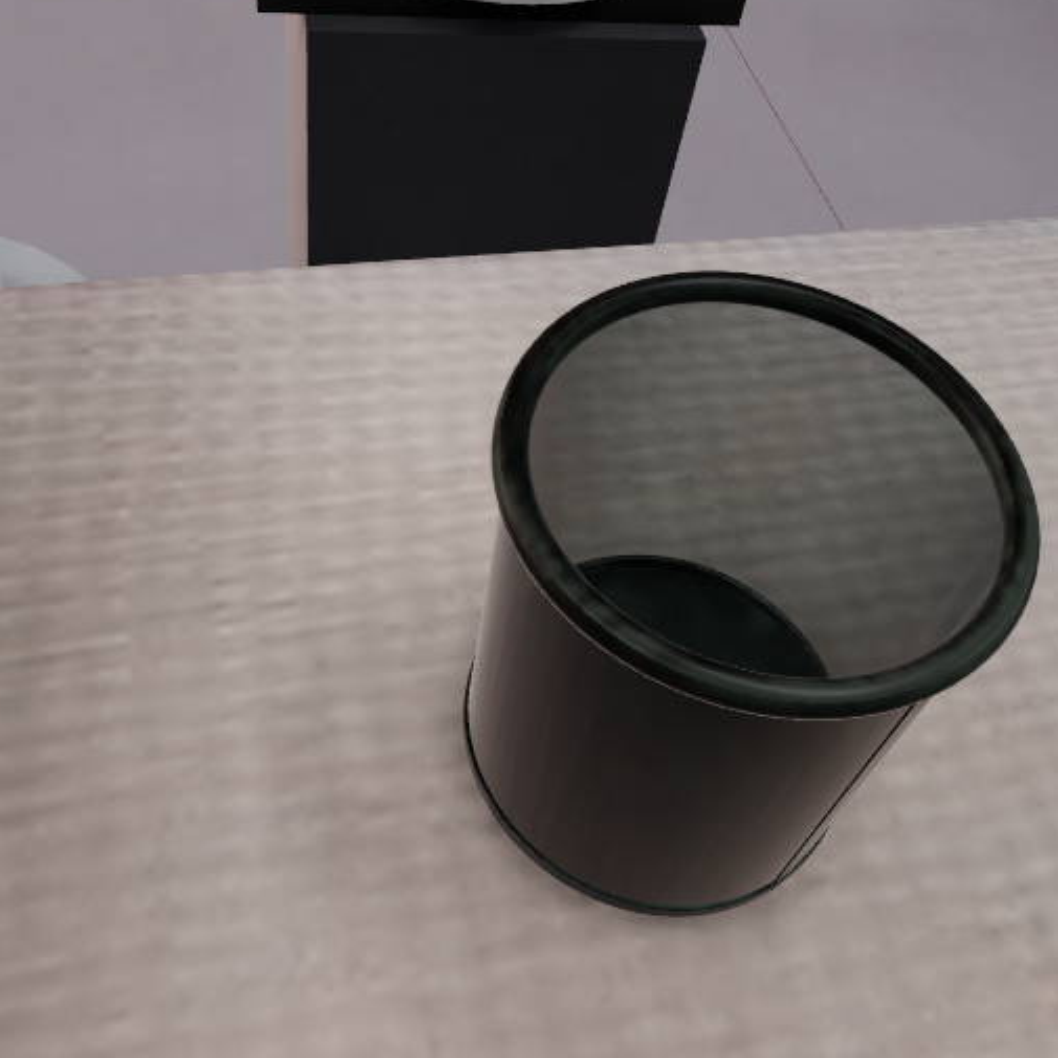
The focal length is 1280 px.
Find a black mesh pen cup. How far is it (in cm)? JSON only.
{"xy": [635, 707], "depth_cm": 18.9}
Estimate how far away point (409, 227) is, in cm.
49.4
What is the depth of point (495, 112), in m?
0.463
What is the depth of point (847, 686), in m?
0.177
